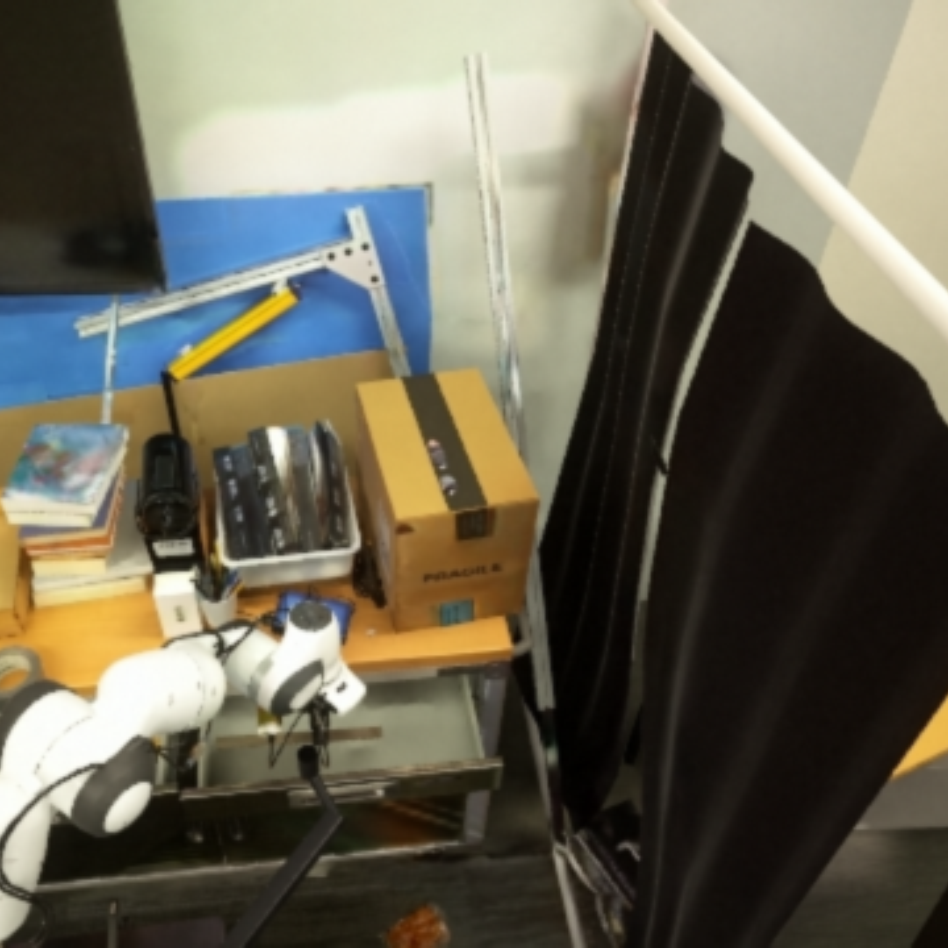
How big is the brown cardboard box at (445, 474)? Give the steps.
True size ≈ 48.9 cm
Edge pixels: (430, 374), (467, 621)
Size in pixels = √((467 − 430)² + (621 − 374)²) = 250 px
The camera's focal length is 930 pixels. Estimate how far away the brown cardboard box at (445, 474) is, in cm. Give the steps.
Depth = focal length × true size / size in pixels = 930 × 48.9 / 250 = 181.9 cm
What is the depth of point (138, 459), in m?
2.354
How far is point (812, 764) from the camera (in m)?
1.121
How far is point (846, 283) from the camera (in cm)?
228.4
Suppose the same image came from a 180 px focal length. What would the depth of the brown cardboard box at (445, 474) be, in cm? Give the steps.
Depth = focal length × true size / size in pixels = 180 × 48.9 / 250 = 35.2 cm
